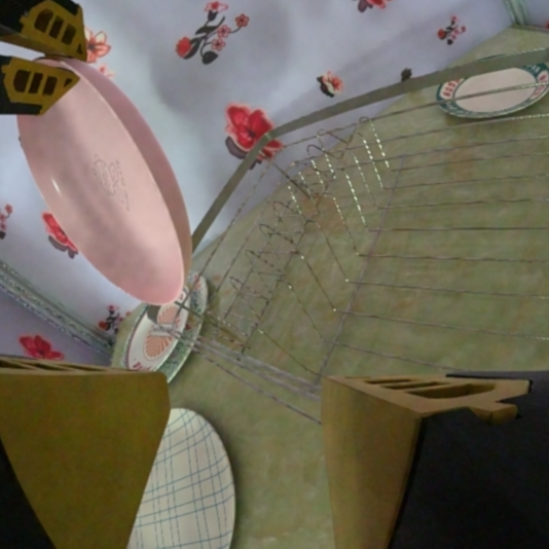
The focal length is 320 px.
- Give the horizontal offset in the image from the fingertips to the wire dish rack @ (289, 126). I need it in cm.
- That's 1.9 centimetres to the right.
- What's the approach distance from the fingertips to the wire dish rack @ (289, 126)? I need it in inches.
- 13.5 inches along the approach axis.
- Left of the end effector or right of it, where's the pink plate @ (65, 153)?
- It's left for the pink plate @ (65, 153).
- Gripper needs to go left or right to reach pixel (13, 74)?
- I'm going with left.
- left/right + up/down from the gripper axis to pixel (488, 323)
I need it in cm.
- To center pixel (488, 323) on the tool axis, the gripper moves 17.0 centimetres to the right and 2.3 centimetres down.
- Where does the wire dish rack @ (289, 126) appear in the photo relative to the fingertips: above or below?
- The wire dish rack @ (289, 126) appears above the fingertips in the photo.
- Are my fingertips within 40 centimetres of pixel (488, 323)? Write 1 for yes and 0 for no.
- 1
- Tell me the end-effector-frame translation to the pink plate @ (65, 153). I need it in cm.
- You'd move 17.1 centimetres to the left, 11.3 centimetres up and 14.3 centimetres forward.
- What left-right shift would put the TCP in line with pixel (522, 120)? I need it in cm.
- 30.0 centimetres to the right, approximately.
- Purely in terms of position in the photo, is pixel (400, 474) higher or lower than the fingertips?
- In the photo, pixel (400, 474) appears lower than the fingertips.
